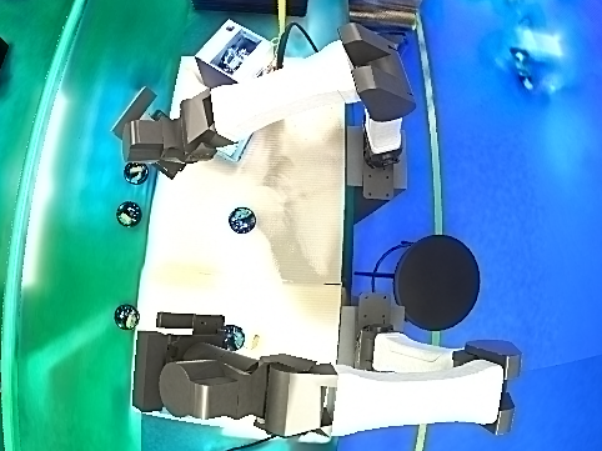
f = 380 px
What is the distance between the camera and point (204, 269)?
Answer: About 78.0 centimetres from the camera.
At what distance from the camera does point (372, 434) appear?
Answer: Point (372, 434) sits about 145.6 centimetres away.
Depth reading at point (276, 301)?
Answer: Maybe 78.1 centimetres.
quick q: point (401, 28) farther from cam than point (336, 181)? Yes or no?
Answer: yes
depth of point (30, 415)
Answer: Estimated at 70.1 centimetres.
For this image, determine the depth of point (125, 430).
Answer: The camera is 72.1 centimetres from point (125, 430).
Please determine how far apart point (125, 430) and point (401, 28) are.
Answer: Around 188.5 centimetres.
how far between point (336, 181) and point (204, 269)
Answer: Looks like 34.0 centimetres.
